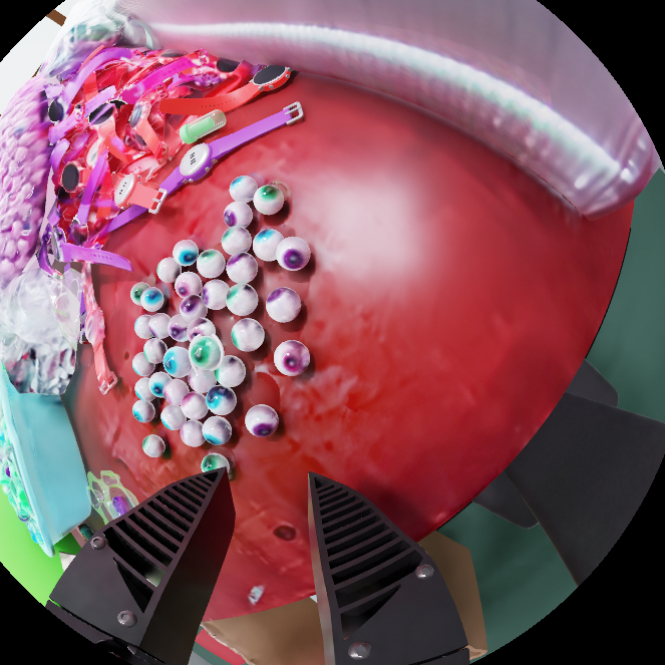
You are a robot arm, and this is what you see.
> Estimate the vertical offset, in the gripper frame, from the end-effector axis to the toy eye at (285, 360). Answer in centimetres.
up: 3.3
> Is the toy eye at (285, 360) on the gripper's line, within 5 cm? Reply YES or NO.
YES
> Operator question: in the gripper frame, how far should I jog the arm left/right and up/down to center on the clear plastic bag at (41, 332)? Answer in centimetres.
left: 27.2 and up: 2.7
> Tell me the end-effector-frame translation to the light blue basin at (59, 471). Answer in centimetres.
left: 28.2, down: 14.3 and forward: 10.3
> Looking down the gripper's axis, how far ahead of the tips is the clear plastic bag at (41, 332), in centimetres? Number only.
12.6
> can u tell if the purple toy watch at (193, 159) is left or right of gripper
left
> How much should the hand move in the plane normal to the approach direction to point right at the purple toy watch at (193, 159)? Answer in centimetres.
left: 7.7 and up: 17.3
